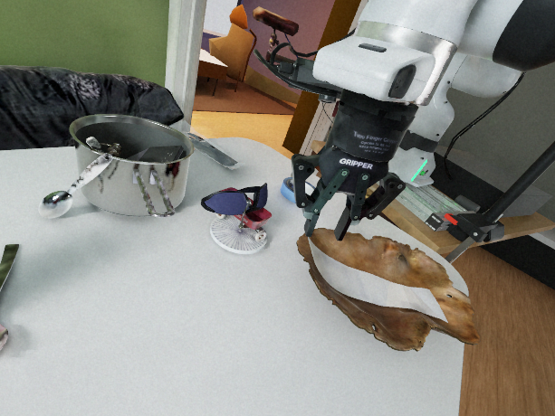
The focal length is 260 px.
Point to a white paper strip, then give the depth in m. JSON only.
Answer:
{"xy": [349, 277], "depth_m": 0.441}

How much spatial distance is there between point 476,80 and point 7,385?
101.3 cm

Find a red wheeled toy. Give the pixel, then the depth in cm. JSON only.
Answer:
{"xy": [250, 221], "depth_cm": 43.4}

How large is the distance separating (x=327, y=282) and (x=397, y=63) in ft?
0.97

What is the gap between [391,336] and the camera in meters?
0.32

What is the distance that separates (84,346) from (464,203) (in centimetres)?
106.7

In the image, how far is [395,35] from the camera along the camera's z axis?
0.21 metres

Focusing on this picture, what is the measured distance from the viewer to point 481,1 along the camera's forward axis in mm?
241

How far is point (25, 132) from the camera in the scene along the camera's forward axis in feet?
2.44

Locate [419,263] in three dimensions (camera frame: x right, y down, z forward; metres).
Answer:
(0.285, 0.113, 0.517)

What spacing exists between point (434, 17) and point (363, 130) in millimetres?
90

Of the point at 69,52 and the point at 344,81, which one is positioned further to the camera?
the point at 69,52

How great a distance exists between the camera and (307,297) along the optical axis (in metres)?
0.40

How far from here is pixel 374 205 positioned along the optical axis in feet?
1.12

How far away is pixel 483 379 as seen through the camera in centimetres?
129.7

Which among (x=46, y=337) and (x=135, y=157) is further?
(x=135, y=157)

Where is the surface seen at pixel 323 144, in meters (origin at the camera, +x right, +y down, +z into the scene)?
(0.186, -0.248, 1.066)

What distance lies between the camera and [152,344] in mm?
270
